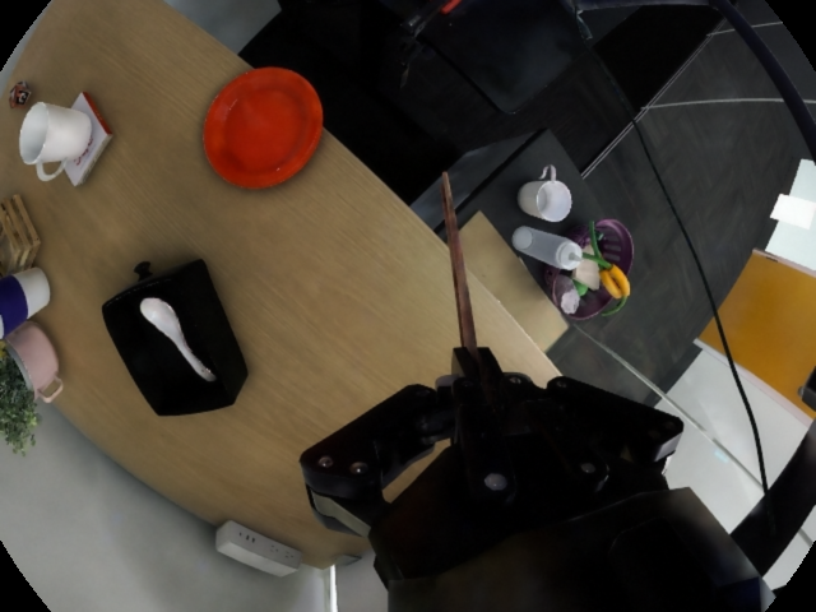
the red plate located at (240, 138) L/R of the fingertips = Left
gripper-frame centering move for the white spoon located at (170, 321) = 33.2 centimetres to the left, 3.3 centimetres down
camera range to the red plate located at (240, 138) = 28.1 centimetres
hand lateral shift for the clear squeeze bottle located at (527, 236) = 18.3 centimetres to the right
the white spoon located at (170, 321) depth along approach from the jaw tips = 16.2 centimetres
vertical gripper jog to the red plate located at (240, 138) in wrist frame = 17.2 centimetres up
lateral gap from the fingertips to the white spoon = 33.2 centimetres to the left
